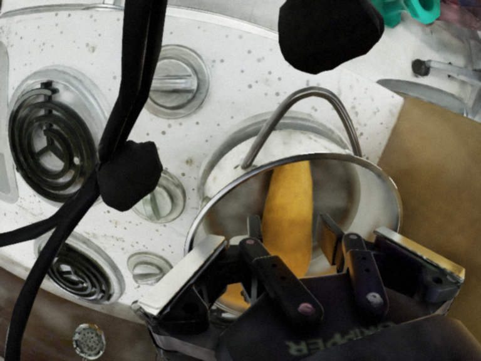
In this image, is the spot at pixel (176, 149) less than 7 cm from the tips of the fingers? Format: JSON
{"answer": false}

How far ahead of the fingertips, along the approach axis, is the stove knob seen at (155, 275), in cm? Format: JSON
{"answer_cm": 3.3}

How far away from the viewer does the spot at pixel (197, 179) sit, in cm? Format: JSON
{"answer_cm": 18.7}

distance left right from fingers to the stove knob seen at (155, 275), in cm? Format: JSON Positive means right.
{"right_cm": -12.2}

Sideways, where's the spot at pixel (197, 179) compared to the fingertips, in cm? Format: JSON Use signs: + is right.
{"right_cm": -6.9}

